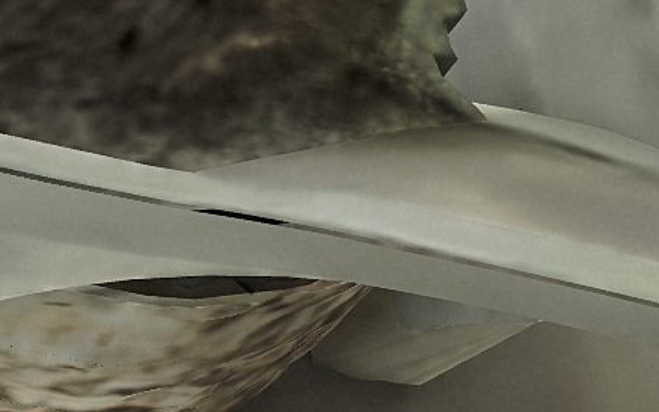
- I'm trying to tell which is farther from the camera, point (116, 115) or point (394, 337).
- point (394, 337)
- How far away does point (350, 142) sit from the point where this was shot? Round it.
- 36 cm
- Would you say point (198, 195) is behind point (543, 157), depth-wise, from the camera's view? True or false?
- false
- Camera-to-point (338, 165) range? Round it.
- 34 cm
